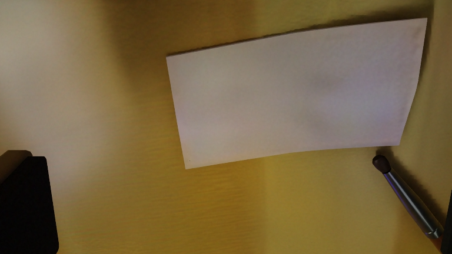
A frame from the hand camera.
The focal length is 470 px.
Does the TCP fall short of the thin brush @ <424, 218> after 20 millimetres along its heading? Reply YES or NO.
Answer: YES.
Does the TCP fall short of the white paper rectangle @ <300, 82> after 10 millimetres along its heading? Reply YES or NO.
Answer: YES.
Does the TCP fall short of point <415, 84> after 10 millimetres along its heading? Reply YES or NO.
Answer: YES.
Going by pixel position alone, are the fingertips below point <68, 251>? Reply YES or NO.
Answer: NO.
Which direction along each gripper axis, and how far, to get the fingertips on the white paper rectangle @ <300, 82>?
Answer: Right: 15 millimetres / up: 13 millimetres / forward: 27 millimetres.
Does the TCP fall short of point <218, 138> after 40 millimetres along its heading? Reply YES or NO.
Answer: NO.
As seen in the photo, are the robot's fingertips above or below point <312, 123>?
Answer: Below.
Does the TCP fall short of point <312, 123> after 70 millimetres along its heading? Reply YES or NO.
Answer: NO.
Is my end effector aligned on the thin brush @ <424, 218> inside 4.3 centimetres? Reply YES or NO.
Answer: NO.
